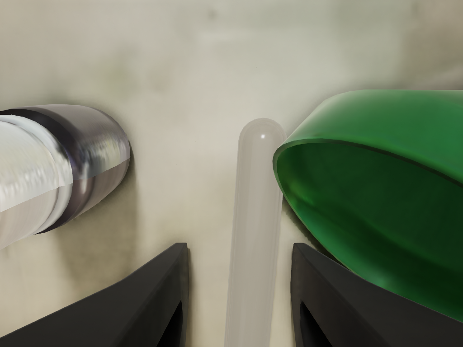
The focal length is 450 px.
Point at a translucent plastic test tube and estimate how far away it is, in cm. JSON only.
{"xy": [252, 208], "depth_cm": 9.7}
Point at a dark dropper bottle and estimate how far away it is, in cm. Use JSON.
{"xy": [92, 155], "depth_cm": 7.7}
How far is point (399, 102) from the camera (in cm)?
6.8
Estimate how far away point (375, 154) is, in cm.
10.2
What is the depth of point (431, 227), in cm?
10.3
